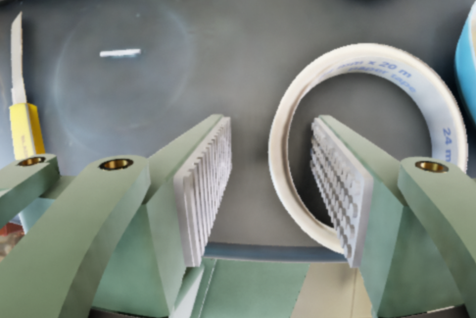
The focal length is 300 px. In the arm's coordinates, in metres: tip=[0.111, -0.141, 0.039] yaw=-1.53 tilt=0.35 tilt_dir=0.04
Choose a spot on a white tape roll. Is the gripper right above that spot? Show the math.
White tape roll: at (428, 90)
Where the gripper would land: (270, 147)
Gap right in the picture ~ 0.070 m
Gap up in the picture ~ 0.024 m
Picture right, in the arm's axes = (cos(yaw), sin(yaw)) = (cos(-1.53), sin(-1.53)) = (0.041, -0.999)
Picture up, in the arm's axes = (-sin(yaw), cos(yaw)) = (0.999, 0.041)
Move = gap right * picture right + gap up * picture up = 0.070 * (0.041, -0.999) + 0.024 * (0.999, 0.041) = (0.027, -0.069) m
New position = tip + move = (0.111, -0.141) + (0.027, -0.069) = (0.138, -0.210) m
Length of the move = sqrt(0.027**2 + (-0.069)**2) = 0.074 m
Lined up (within 0.02 m)? 0.074 >= 0.02, so no
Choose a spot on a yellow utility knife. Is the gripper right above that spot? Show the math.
Yellow utility knife: at (22, 134)
Where the gripper would land: (270, 147)
Gap right in the picture ~ -0.136 m
Gap up in the picture ~ 0.005 m
Picture right, in the arm's axes = (cos(yaw), sin(yaw)) = (cos(-1.53), sin(-1.53)) = (0.041, -0.999)
Picture up, in the arm's axes = (-sin(yaw), cos(yaw)) = (0.999, 0.041)
Move = gap right * picture right + gap up * picture up = -0.136 * (0.041, -0.999) + 0.005 * (0.999, 0.041) = (-0.001, 0.136) m
New position = tip + move = (0.111, -0.141) + (-0.001, 0.136) = (0.110, -0.005) m
Length of the move = sqrt((-0.001)**2 + 0.136**2) = 0.136 m
Lined up (within 0.02 m)? 0.136 >= 0.02, so no
